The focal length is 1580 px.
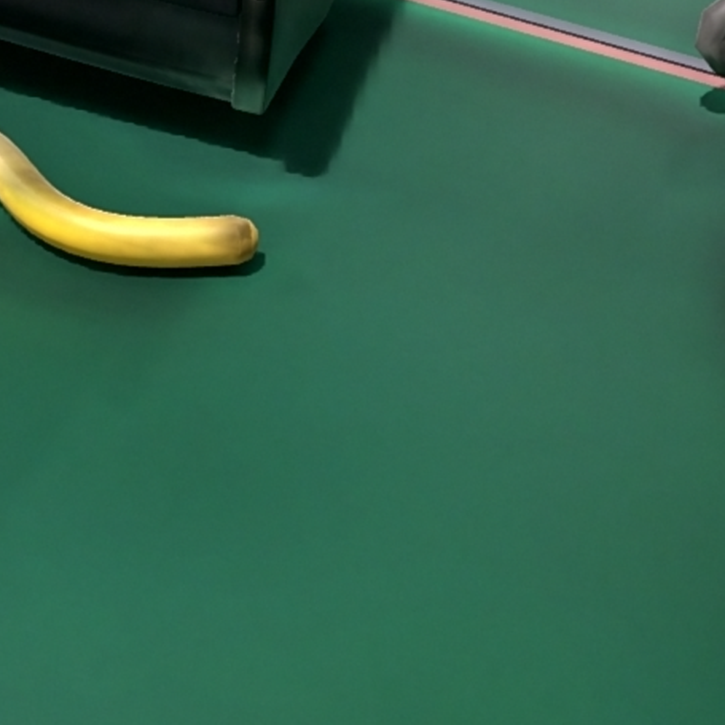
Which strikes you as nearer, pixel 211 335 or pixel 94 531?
pixel 94 531

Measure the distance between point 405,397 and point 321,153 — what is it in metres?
0.047

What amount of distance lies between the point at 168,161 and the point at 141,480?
0.057 meters

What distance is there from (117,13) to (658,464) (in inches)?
3.57

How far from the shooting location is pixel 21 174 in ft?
0.646

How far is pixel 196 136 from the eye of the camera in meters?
0.215

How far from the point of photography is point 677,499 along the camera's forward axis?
174mm

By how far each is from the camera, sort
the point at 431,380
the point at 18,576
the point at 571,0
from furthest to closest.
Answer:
the point at 571,0, the point at 431,380, the point at 18,576

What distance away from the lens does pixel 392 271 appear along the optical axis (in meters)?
0.198

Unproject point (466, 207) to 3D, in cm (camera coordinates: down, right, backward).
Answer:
(-2.0, 1.3, -20.8)

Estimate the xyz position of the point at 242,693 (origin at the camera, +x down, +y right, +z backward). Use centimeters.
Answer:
(3.2, -1.1, -15.1)

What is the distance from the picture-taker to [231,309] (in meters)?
0.190

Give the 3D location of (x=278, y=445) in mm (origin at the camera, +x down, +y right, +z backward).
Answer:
(9, -9, -175)

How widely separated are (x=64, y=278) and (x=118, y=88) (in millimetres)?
41

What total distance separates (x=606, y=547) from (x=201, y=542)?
43 millimetres

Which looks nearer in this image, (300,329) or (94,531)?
(94,531)

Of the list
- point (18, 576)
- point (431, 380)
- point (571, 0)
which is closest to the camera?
point (18, 576)

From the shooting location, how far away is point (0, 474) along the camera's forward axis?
169mm

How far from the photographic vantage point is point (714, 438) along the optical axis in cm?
18.1

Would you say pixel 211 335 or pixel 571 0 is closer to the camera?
pixel 211 335

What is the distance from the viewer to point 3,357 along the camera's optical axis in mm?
182

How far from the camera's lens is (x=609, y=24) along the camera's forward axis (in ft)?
0.794
